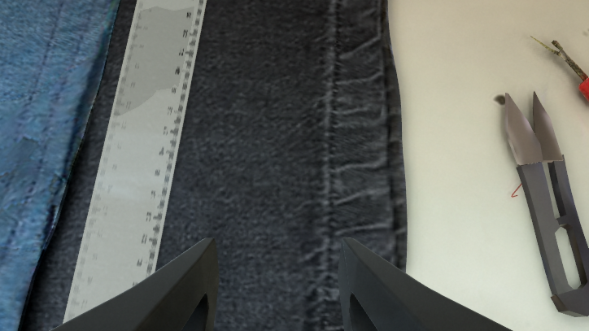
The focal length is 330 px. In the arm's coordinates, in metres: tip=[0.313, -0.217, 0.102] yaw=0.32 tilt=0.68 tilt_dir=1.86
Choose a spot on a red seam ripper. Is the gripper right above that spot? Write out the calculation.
Red seam ripper: at (578, 70)
Going straight down, the gripper lands at: (274, 255)
Error right in the picture ≈ 0.148 m
Error up in the picture ≈ 0.089 m
Picture right, in the arm's axes = (cos(yaw), sin(yaw)) = (cos(0.32), sin(0.32)) = (0.949, 0.315)
Picture up, in the arm's axes = (-sin(yaw), cos(yaw)) = (-0.315, 0.949)
Move = error right × picture right + error up × picture up = 0.148 × (0.949, 0.315) + 0.089 × (-0.315, 0.949) = (0.112, 0.131) m
Goal = tip + move = (0.313, -0.217) + (0.112, 0.131) = (0.425, -0.086) m
Distance to move = √(0.112² + 0.131²) = 0.172 m
Lined up (within 0.02 m)? 0.172 ≥ 0.02, so no
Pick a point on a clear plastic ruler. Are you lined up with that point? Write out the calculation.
Clear plastic ruler: at (146, 153)
Going straight down, the gripper lands at: (274, 255)
Error right in the picture ≈ -0.059 m
Error up in the picture ≈ 0.046 m
Picture right, in the arm's axes = (cos(yaw), sin(yaw)) = (cos(0.32), sin(0.32)) = (0.949, 0.315)
Picture up, in the arm's axes = (-sin(yaw), cos(yaw)) = (-0.315, 0.949)
Move = error right × picture right + error up × picture up = -0.059 × (0.949, 0.315) + 0.046 × (-0.315, 0.949) = (-0.070, 0.025) m
Goal = tip + move = (0.313, -0.217) + (-0.070, 0.025) = (0.243, -0.192) m
Distance to move = √((-0.070)² + 0.025²) = 0.074 m
Lined up (within 0.02 m)? 0.074 ≥ 0.02, so no
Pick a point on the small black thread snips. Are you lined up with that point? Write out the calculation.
Small black thread snips: at (546, 141)
Going straight down, the gripper lands at: (274, 255)
Error right in the picture ≈ 0.131 m
Error up in the picture ≈ 0.054 m
Picture right, in the arm's axes = (cos(yaw), sin(yaw)) = (cos(0.32), sin(0.32)) = (0.949, 0.315)
Picture up, in the arm's axes = (-sin(yaw), cos(yaw)) = (-0.315, 0.949)
Move = error right × picture right + error up × picture up = 0.131 × (0.949, 0.315) + 0.054 × (-0.315, 0.949) = (0.107, 0.093) m
Goal = tip + move = (0.313, -0.217) + (0.107, 0.093) = (0.420, -0.124) m
Distance to move = √(0.107² + 0.093²) = 0.142 m
Lined up (within 0.02 m)? 0.142 ≥ 0.02, so no
